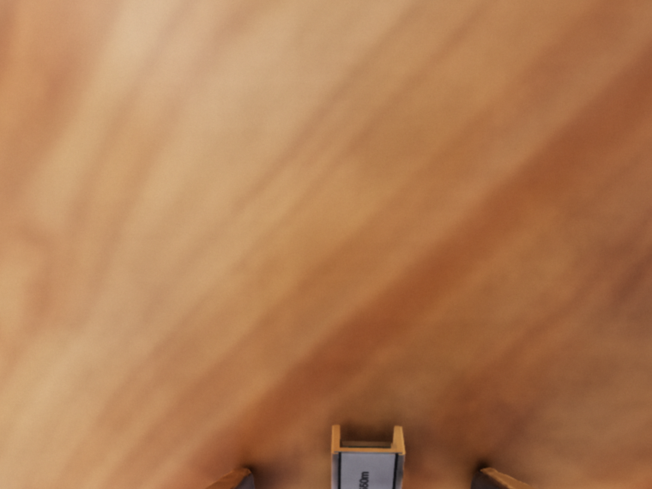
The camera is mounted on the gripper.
Not the pixel distance, the real one: how far is the spot at (123, 27) from the spot at (371, 169)? Tell me briefly.
=> Around 3.7cm.
Not the pixel distance, the real one: how far is the spot at (418, 312) from the spot at (631, 430)? Tell me briefly.
=> Around 5.1cm.
Not the pixel distance, the real one: how far is the spot at (11, 38) from the spot at (306, 214)? Tell me briefly.
=> Around 4.4cm.
Depth of the spot at (418, 312) from the viewer? Answer in a sentence.
=> I'd say 7.9cm.
For this image, determine the depth of the spot at (347, 259). Tell me briefly.
=> About 7.5cm.
How far is the spot at (123, 27) from where the picture was taken? Answer in a sentence.
=> I'd say 6.0cm.
Which one is closer up, the spot at (11, 38) or the spot at (631, 430)? Answer in a sentence.
=> That's the spot at (11, 38).
